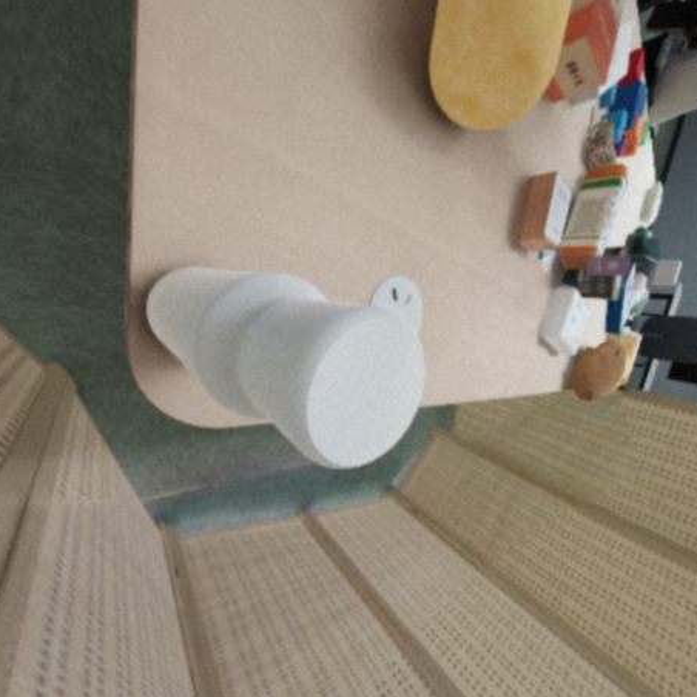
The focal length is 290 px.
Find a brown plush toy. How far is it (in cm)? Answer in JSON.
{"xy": [609, 370], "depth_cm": 70.4}
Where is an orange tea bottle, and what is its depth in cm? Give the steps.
Position in the image: (580, 236)
Edges: (575, 203), (614, 217)
Apparent size = sqrt((614 - 575)^2 + (217 - 203)^2) = 41 px
Real size ≈ 6.7 cm
Depth = focal length * real size / apparent size = 290 * 6.7 / 41 = 47.4 cm
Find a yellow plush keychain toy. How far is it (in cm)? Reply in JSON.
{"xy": [505, 47], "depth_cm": 18.0}
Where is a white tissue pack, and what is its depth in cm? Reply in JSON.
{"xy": [568, 333], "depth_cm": 54.5}
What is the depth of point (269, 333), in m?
0.062
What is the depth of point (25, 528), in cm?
27.6
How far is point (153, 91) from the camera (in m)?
0.134
